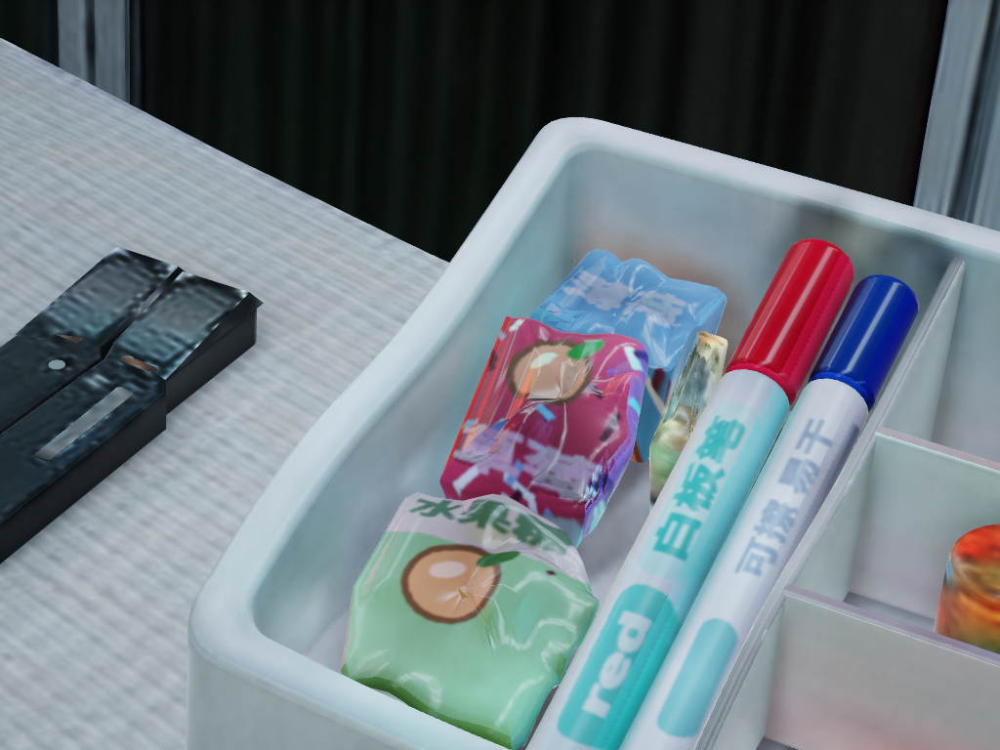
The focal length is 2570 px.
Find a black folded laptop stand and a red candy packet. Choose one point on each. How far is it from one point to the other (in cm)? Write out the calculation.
Black folded laptop stand: at (78, 373), depth: about 84.1 cm
Red candy packet: at (534, 402), depth: about 48.6 cm
Offset in the image plane: about 14.5 cm
Depth offset = 84.1 - 48.6 = 35.5 cm
Total distance = sqrt(offset in the image plane^2 + depth offset^2) = sqrt(14.5^2 + 35.5^2) = 38.3 cm
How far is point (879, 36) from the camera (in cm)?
129.8
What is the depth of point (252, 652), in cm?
43.7
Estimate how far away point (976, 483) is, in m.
0.47
